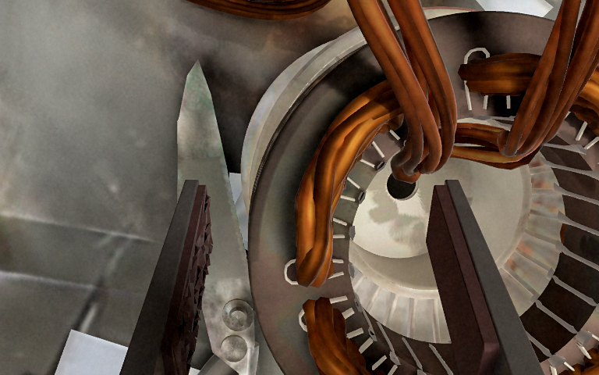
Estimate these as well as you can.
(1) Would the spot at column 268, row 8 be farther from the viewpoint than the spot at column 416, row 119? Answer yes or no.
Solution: Yes.
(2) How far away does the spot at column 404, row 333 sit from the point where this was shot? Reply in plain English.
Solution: Close to 0.238 m.
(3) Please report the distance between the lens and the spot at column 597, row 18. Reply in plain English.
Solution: Roughly 0.132 m.
